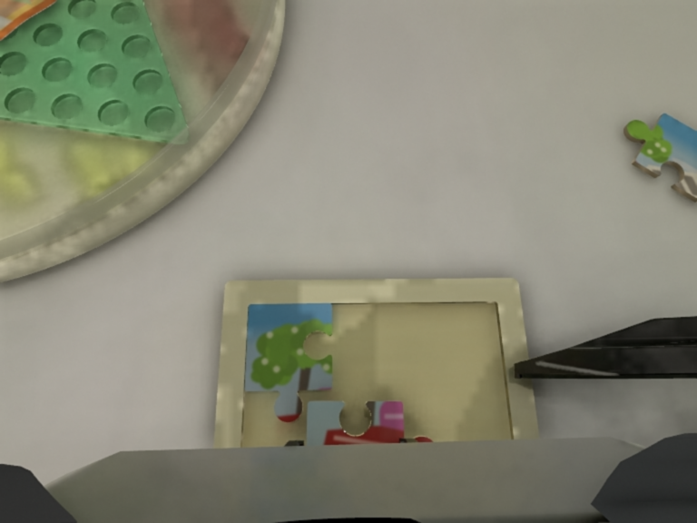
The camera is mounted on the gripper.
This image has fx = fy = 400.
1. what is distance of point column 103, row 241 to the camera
Roughly 15.1 cm.
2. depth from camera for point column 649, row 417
About 14.1 cm from the camera.
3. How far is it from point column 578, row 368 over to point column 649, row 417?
About 5.1 cm, straight-line.
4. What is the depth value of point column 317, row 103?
Close to 17.2 cm.
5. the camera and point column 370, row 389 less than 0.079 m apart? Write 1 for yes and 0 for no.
0
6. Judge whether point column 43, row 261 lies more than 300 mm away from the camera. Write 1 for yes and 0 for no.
0
